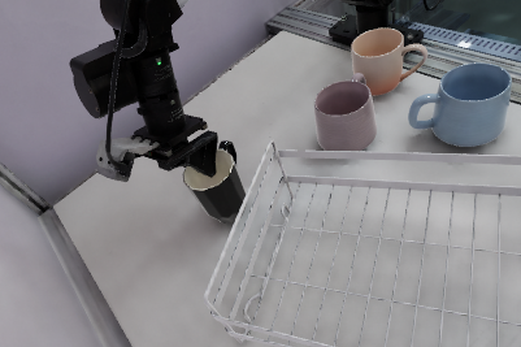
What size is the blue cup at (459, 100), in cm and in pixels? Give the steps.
Actual size: about 12.3 cm
Endpoints: (452, 144), (466, 63)
Size in the image = sqrt((466 - 452)^2 + (144 - 63)^2) = 82 px
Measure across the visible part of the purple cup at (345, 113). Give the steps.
Actual size: about 9.5 cm
Endpoints: (314, 118), (374, 109)
Size in the image = sqrt((374 - 314)^2 + (118 - 109)^2) = 61 px
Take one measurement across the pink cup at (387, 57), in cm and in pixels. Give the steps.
Actual size: about 11.4 cm
Endpoints: (365, 32), (405, 78)
Size in the image = sqrt((405 - 365)^2 + (78 - 32)^2) = 61 px
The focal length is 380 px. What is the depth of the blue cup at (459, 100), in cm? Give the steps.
Depth = focal length * actual size / size in the image = 380 * 12.3 / 82 = 57.0 cm
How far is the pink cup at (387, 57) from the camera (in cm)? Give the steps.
Depth = focal length * actual size / size in the image = 380 * 11.4 / 61 = 71.0 cm
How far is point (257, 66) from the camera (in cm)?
92.1
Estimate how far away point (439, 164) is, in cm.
60.1
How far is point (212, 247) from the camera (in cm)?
64.7
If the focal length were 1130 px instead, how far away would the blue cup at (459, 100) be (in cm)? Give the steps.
Depth = focal length * actual size / size in the image = 1130 * 12.3 / 82 = 169.5 cm
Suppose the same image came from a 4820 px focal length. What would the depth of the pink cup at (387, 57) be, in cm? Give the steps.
Depth = focal length * actual size / size in the image = 4820 * 11.4 / 61 = 900.8 cm
